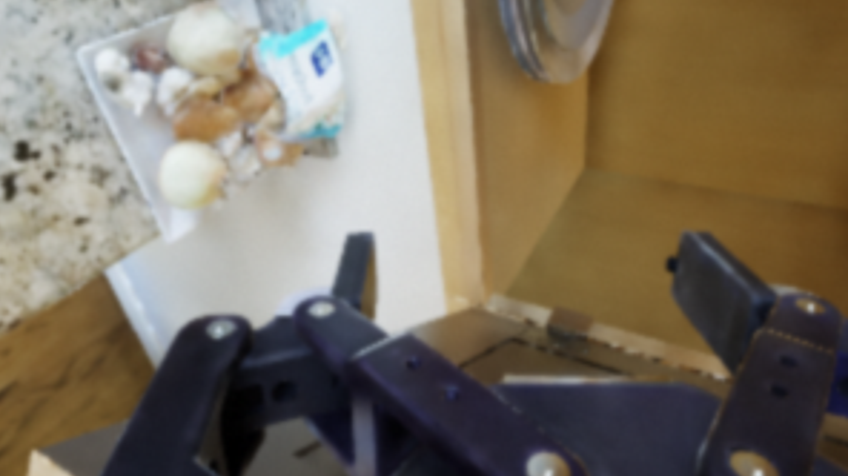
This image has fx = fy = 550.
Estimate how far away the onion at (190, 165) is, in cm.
70.7
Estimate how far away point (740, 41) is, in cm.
55.5
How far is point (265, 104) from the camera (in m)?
0.79
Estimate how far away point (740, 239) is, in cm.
55.7
